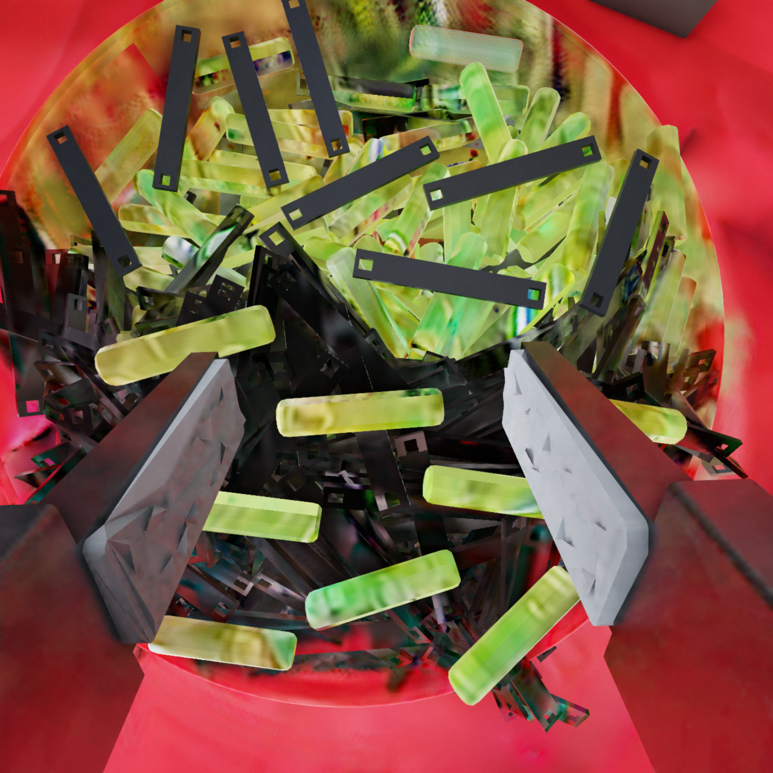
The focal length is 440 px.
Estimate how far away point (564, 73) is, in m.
0.15
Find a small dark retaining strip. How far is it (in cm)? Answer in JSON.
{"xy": [619, 231], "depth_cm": 12.4}
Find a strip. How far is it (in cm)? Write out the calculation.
Pixel: (249, 80)
Edge pixels: (232, 33), (278, 185)
Span in pixels = sqrt((278 - 232)**2 + (185 - 33)**2) = 159 px
True span ~ 5.4 cm
Distance from the camera = focal length * true span / span in pixels = 440 * 5.4 / 159 = 14.9 cm
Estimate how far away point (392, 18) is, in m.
0.16
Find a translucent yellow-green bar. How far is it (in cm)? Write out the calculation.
Pixel: (404, 402)
Edge pixels: (276, 418), (443, 406)
Span in pixels = sqrt((443 - 276)**2 + (418 - 406)**2) = 167 px
True span ~ 3.8 cm
Distance from the camera = focal length * true span / span in pixels = 440 * 3.8 / 167 = 10.0 cm
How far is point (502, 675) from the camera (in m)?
0.10
